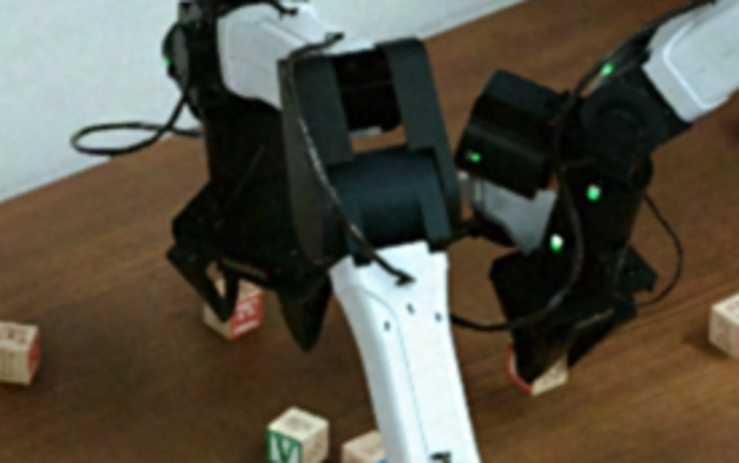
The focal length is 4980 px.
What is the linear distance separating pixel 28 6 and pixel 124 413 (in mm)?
339

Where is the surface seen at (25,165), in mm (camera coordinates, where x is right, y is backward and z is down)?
(-255, -3685, -49)

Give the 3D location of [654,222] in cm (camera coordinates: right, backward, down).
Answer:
(21.0, -367.9, -0.7)

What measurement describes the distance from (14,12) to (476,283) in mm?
388

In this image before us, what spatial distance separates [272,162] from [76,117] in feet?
1.346

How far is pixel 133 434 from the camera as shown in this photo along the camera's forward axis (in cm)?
343.5

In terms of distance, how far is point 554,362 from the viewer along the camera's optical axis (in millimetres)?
3406

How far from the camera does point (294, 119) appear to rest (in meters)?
3.046

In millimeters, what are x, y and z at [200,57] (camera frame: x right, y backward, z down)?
(-111, -3255, -113)

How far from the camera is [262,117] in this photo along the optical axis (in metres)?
3.297

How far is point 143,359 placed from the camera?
3.513 meters

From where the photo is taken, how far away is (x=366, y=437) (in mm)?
3384

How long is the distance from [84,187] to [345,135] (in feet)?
2.273

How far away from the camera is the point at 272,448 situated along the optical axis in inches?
133.87

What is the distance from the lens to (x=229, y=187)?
3.337 m

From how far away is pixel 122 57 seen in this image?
12.137ft
